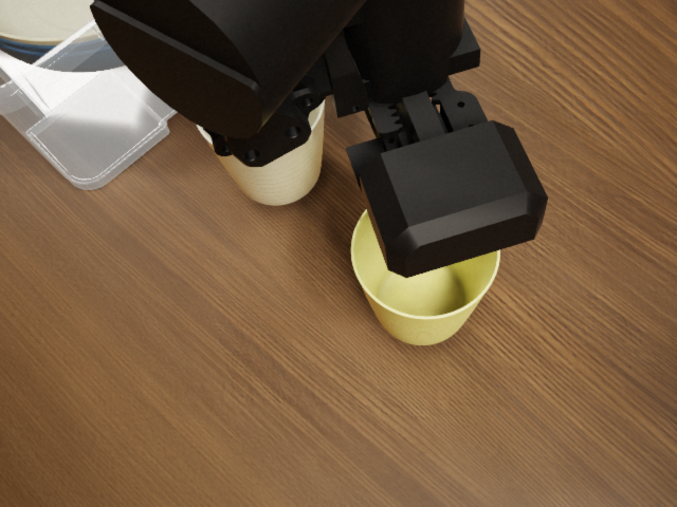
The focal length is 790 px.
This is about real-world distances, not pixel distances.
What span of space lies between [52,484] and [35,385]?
0.06 metres

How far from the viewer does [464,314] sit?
410 millimetres

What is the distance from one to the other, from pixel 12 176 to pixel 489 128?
375mm

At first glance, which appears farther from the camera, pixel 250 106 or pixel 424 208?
pixel 424 208

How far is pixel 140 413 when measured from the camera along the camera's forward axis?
0.47m

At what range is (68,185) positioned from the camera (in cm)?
53.7

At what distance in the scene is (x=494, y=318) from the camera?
478 mm

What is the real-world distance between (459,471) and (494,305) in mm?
102

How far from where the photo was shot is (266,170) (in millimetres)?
455

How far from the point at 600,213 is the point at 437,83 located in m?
0.23

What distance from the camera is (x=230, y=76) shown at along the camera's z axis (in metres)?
0.20

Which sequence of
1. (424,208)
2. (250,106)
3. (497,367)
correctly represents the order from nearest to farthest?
(250,106) → (424,208) → (497,367)

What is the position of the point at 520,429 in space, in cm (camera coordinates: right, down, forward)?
(10.4, 10.0, 45.1)

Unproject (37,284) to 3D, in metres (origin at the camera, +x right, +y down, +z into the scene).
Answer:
(-0.193, 0.020, 0.509)

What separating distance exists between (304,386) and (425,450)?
80 mm

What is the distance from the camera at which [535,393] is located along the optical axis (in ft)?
1.50

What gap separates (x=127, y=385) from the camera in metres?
0.48

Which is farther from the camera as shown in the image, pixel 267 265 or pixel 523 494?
pixel 267 265

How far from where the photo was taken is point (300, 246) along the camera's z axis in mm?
506

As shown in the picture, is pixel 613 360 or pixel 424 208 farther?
pixel 613 360

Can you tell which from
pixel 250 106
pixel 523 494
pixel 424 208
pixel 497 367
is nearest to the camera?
pixel 250 106

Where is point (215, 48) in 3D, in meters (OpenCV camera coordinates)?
(-0.030, -0.051, 0.196)
